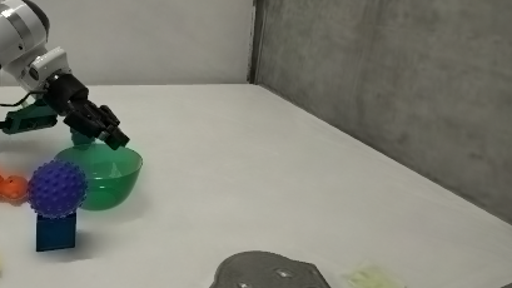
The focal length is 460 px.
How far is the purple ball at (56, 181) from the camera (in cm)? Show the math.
True span ~ 8.1 cm
Endpoints: (54, 161), (61, 217)
Span in pixels = sqrt((61 - 54)**2 + (217 - 161)**2) = 56 px
Depth = focal length * true span / span in pixels = 460 * 8.1 / 56 = 66.5 cm
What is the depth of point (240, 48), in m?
1.781
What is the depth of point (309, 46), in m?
1.565
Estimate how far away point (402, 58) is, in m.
1.226
